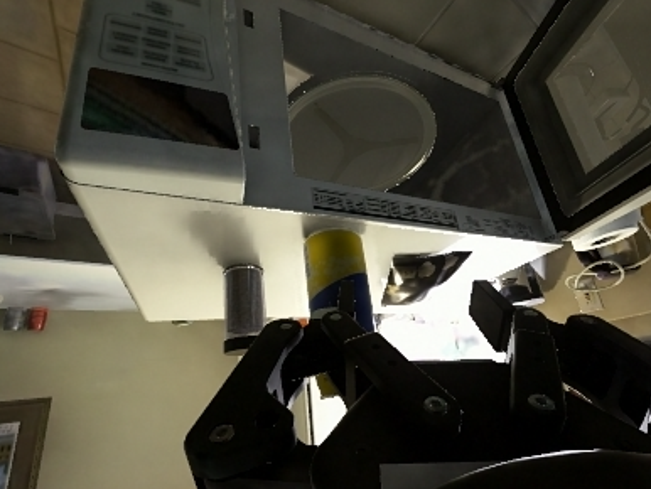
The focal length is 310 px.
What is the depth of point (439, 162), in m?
0.621
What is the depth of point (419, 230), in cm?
31.9
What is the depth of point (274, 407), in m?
0.078
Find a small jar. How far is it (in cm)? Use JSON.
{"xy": [240, 289], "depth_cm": 31.9}
